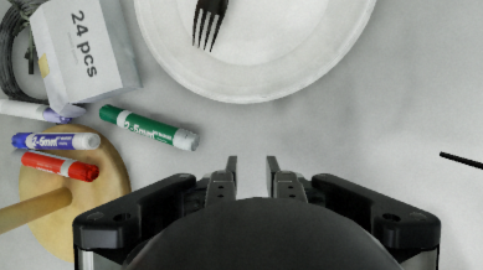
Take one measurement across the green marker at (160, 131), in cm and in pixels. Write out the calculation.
Actual span ~ 9.2 cm
Edges: (118, 117), (198, 144)
Apparent span = sqrt((198 - 118)**2 + (144 - 117)**2) = 84 px
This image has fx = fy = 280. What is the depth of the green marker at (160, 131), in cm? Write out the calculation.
Depth = focal length * actual span / apparent span = 280 * 9.2 / 84 = 30.7 cm
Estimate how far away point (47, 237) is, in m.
0.34
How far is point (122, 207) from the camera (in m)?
0.11
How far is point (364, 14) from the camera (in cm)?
21.4
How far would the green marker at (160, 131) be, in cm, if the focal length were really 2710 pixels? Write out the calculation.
Depth = focal length * actual span / apparent span = 2710 * 9.2 / 84 = 296.8 cm
